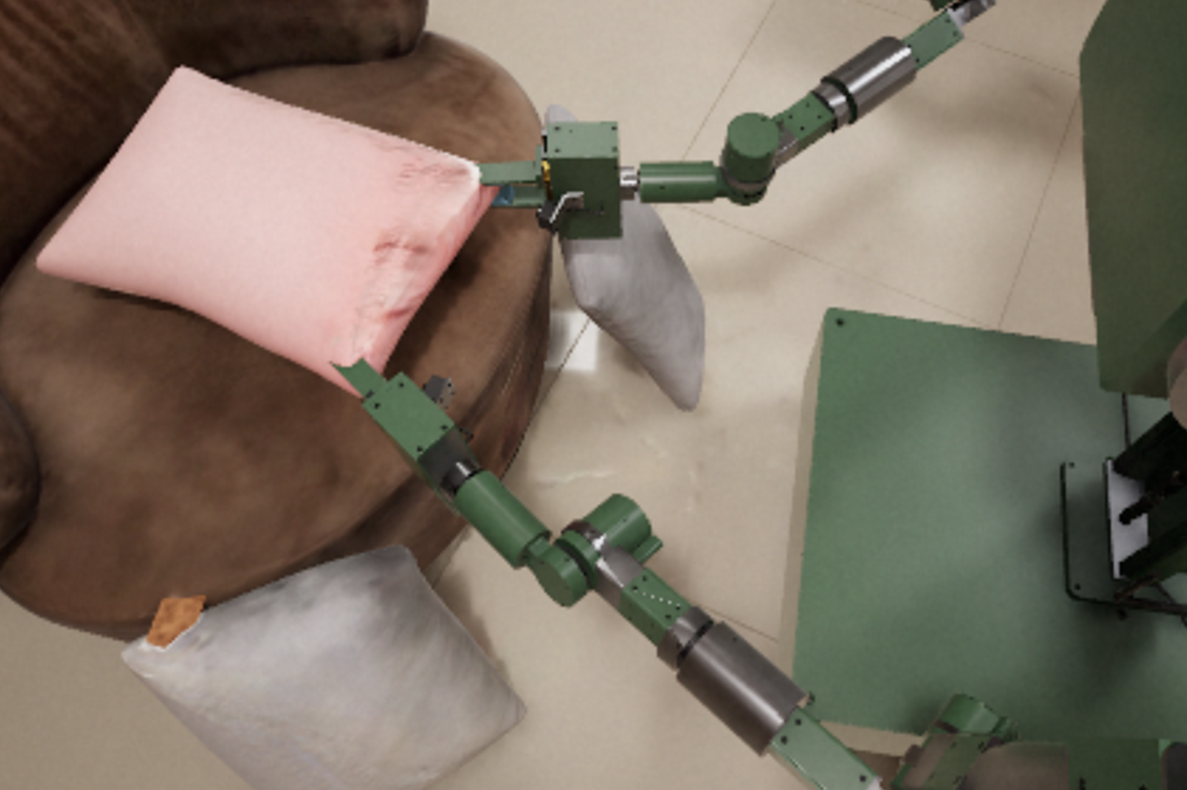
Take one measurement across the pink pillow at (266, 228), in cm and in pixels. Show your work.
Actual size ≈ 23.7 cm
Edge pixels: (227, 327), (312, 113)
Size in the image = √((312 − 227)² + (327 − 113)²) = 230 px
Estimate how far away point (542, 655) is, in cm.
128.0
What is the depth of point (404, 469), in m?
1.004
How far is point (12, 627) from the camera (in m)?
1.265
